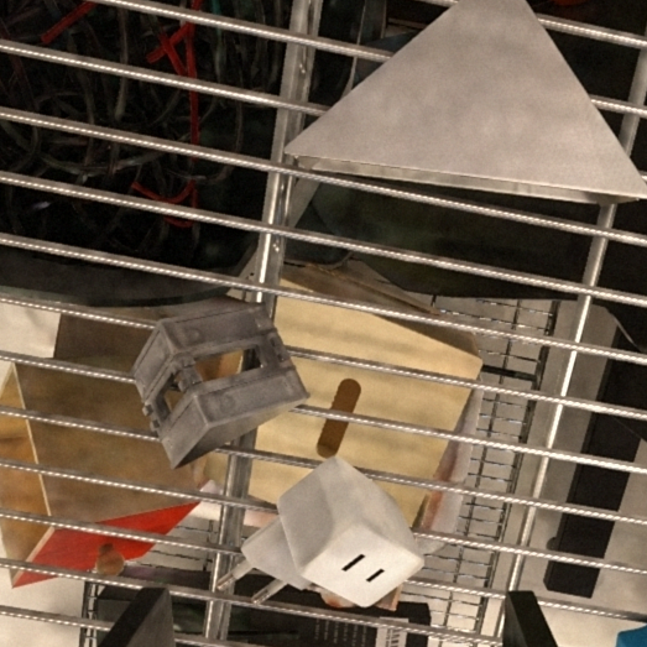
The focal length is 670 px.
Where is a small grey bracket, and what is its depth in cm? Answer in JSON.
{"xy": [202, 419], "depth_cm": 20.7}
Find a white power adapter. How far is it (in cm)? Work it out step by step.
Location: (311, 532)
Edge pixels: (274, 518), (379, 599)
Size in pixels = √((379 - 274)² + (599 - 518)²) = 133 px
Physical size ≈ 4.6 cm
Distance from the camera = focal length · physical size / size in pixels = 670 · 4.6 / 133 = 23.2 cm
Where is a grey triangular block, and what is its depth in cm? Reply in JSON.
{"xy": [527, 108], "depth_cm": 18.4}
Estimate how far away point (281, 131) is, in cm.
22.1
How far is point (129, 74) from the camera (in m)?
0.215
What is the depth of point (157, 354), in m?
0.218
